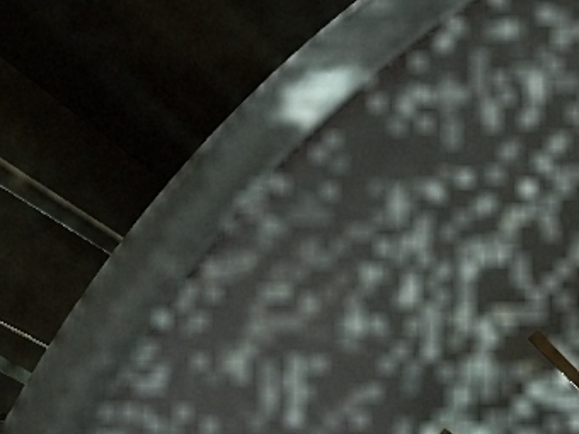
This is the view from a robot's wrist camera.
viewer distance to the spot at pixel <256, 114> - 0.166 meters.
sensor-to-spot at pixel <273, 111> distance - 0.164 meters.
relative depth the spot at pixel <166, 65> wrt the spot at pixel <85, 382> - 0.863 meters.
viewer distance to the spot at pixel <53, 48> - 1.070 meters.
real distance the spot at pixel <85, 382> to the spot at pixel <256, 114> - 0.051 meters.
